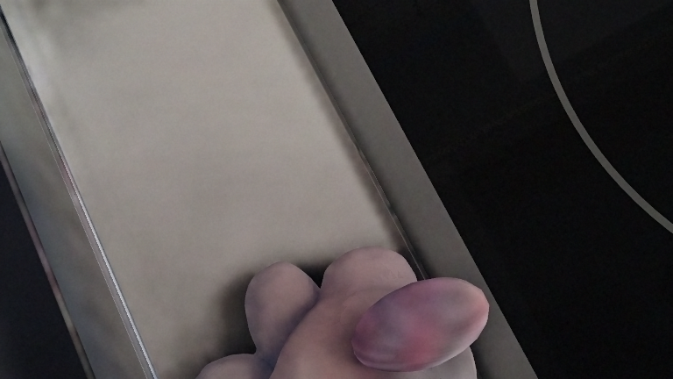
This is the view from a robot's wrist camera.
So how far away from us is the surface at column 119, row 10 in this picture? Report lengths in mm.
125 millimeters
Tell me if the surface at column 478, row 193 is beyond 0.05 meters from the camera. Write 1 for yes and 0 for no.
1
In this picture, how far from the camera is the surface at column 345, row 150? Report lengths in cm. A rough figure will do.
11 centimeters
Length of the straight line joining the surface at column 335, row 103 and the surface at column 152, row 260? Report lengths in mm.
42 millimeters
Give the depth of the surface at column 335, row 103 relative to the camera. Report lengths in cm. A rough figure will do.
11 centimeters
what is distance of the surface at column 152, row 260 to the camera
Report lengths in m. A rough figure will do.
0.12 meters
